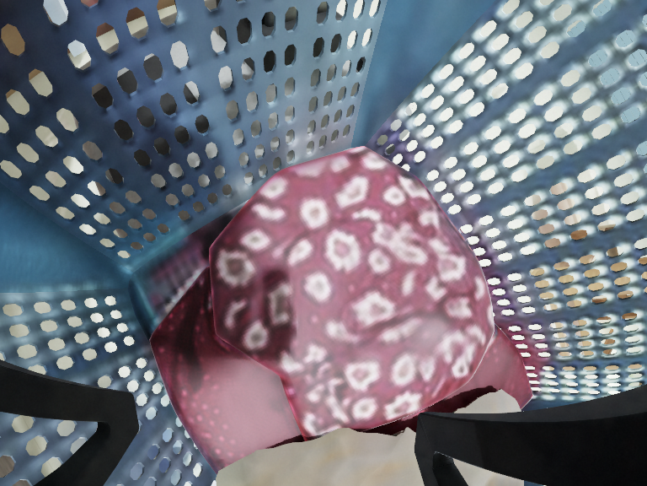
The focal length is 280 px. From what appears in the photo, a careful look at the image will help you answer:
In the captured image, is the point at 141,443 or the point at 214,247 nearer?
the point at 141,443

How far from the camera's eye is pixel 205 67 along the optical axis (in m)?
0.118

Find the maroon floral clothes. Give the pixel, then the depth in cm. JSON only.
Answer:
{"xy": [354, 230], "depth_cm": 23.6}

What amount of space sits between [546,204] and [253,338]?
253mm

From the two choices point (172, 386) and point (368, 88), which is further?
point (368, 88)

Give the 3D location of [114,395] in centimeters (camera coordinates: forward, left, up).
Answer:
(5.7, 6.1, -4.4)

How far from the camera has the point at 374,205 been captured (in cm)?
24.4

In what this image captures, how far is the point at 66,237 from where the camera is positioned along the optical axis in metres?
0.132

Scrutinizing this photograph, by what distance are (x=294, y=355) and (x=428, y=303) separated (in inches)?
4.53

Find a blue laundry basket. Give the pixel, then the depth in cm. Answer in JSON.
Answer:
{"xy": [422, 45], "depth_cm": 17.1}

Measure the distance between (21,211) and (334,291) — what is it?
233mm

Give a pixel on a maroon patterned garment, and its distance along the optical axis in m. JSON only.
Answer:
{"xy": [229, 382], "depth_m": 0.199}

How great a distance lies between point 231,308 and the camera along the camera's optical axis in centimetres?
21.1

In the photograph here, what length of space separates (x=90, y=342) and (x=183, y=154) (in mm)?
148

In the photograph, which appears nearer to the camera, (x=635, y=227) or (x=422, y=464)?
(x=422, y=464)

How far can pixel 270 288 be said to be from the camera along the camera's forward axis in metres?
0.220

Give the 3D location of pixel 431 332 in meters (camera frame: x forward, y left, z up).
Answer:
(0.203, -0.086, -0.071)

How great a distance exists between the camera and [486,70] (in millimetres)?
151

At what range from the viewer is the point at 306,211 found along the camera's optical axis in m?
0.237

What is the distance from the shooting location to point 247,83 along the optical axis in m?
0.145
